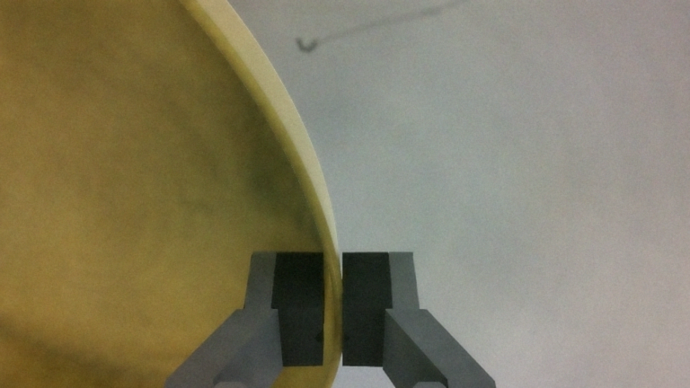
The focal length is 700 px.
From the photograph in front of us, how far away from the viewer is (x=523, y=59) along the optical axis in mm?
244

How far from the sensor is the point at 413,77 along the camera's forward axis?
0.263 meters

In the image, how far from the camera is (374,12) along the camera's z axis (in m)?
0.252

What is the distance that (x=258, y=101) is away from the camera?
0.110 meters

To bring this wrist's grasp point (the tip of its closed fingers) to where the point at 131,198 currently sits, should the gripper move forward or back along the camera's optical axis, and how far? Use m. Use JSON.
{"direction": "forward", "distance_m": 0.022}

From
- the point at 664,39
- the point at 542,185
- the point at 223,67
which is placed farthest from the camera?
the point at 542,185

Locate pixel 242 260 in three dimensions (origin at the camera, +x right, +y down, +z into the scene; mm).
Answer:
(-25, 16, 170)

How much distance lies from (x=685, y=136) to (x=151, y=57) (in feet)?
0.607

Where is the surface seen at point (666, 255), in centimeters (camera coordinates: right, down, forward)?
(12.6, 2.4, 27.5)

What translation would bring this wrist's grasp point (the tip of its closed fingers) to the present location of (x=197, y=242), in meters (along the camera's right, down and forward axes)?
(-0.034, -0.004, 0.022)

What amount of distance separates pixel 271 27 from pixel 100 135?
12.4 cm

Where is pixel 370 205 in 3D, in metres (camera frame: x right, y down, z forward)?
(0.011, 0.005, 0.312)

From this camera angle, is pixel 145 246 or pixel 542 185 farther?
pixel 542 185

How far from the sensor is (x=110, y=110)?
155 mm

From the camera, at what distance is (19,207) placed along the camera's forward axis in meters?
0.193

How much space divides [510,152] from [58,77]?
0.561ft

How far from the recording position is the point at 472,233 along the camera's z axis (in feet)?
0.991

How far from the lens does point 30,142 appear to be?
17.3 centimetres

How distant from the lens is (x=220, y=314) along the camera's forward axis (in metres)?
0.188

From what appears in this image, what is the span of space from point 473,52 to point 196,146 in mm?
130

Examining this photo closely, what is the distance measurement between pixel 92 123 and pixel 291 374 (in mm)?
78

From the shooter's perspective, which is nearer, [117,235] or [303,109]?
[117,235]

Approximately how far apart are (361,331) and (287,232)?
0.108 feet

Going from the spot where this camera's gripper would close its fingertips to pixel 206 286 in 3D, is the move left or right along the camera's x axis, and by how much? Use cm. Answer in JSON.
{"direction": "left", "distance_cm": 3.4}

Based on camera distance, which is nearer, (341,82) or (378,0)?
(378,0)

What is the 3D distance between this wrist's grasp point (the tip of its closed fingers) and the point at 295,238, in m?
0.013

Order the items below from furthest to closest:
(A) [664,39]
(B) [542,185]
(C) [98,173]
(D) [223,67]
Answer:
(B) [542,185] > (A) [664,39] > (C) [98,173] > (D) [223,67]
